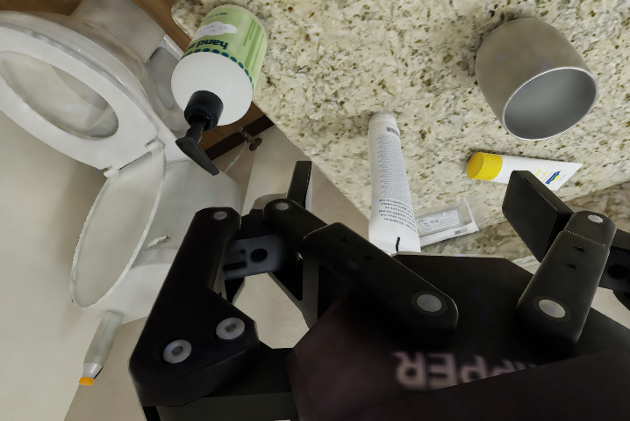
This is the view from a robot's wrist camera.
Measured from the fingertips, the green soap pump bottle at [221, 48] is 0.209 m away.
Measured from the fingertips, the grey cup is 0.207 m away.
